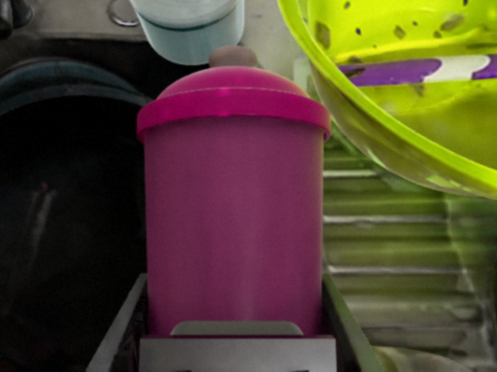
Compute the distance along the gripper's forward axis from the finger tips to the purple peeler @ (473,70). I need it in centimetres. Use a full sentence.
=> The gripper's remaining advance to be level with the purple peeler @ (473,70) is 12.1 cm.
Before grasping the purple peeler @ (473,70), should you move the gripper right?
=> Yes
